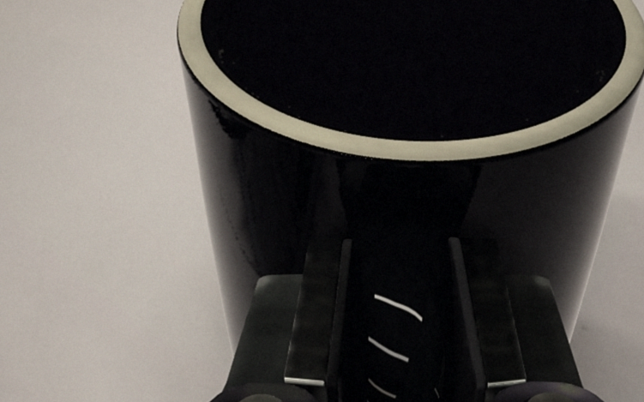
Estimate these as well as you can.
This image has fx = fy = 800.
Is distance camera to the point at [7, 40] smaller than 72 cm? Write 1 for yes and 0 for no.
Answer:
1
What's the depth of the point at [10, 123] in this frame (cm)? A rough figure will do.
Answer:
29
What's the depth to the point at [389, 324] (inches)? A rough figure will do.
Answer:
4
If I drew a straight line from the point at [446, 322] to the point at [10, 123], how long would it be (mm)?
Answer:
225
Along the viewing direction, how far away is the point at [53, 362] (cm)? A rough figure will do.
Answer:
22
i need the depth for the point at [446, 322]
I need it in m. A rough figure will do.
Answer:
0.10
